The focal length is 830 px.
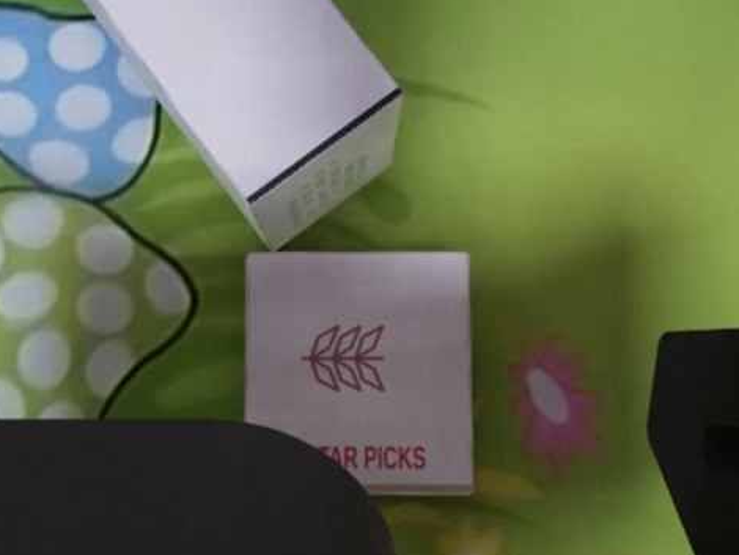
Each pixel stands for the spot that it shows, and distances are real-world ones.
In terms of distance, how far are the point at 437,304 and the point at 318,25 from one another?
2.08 inches

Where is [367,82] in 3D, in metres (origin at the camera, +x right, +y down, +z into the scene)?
(-0.001, -0.034, 0.145)

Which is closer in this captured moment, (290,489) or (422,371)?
(290,489)

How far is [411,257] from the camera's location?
0.476ft

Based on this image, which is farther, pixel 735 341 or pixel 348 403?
pixel 348 403

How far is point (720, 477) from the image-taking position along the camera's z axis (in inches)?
3.57

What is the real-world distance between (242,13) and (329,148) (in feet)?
0.094

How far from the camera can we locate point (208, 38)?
146 mm

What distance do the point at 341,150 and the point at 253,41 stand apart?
2.4cm

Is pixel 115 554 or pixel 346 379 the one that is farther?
pixel 346 379

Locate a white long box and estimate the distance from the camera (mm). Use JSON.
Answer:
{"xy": [335, 128], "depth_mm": 144}

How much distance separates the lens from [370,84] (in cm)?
14.5

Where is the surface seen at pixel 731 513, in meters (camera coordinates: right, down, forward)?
(0.037, 0.024, 0.087)

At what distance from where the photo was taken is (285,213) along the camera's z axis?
161 mm

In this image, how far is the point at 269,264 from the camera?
0.472 feet

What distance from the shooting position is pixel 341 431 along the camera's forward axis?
140 mm

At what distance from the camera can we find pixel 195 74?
0.144 metres
